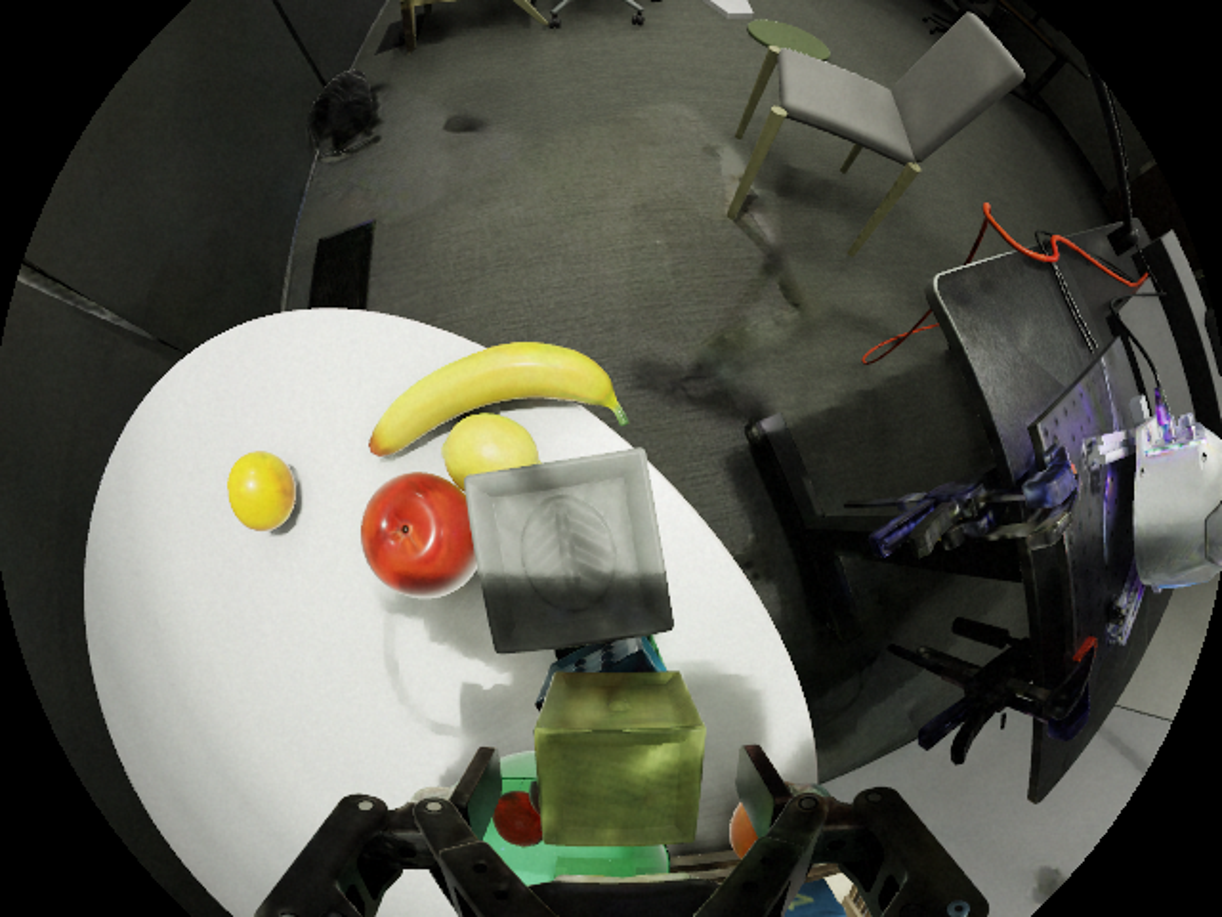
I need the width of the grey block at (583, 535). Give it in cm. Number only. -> 5.3
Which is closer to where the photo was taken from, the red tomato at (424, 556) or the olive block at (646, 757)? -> olive block
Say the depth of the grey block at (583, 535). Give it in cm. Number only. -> 12.1
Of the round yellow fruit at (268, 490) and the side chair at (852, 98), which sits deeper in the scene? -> side chair
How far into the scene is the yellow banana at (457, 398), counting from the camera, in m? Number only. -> 0.254
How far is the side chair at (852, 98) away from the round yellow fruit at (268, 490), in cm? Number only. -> 139.3
